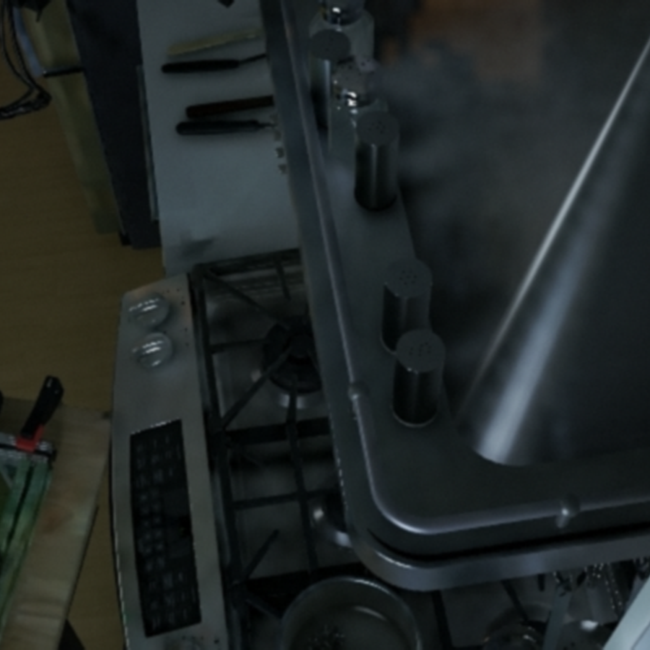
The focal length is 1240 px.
Operator: Which lies at the greater depth: the shaker located at (410, 398) or the range knob located at (155, 346)?
Robot: The range knob.
Operator: Before the grasp: does the shaker located at (410, 398) fit within a 0.01 m grip aperture?
Robot: No.
